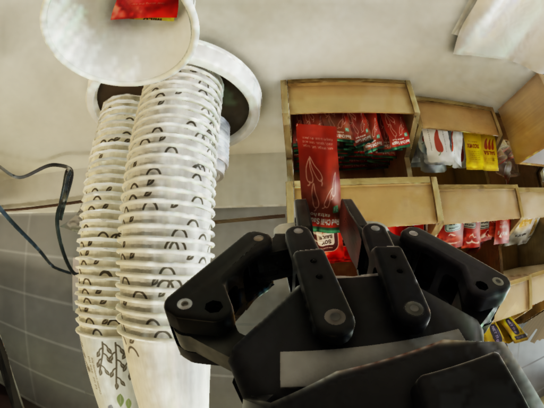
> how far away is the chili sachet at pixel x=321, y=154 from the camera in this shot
6.7 in
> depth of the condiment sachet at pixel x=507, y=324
9.2 in
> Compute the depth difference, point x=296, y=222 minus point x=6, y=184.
-15.5 in
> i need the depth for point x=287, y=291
18.0 in
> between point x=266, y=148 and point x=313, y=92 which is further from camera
point x=266, y=148
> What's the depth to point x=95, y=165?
9.9 in
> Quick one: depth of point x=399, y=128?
11.9 in
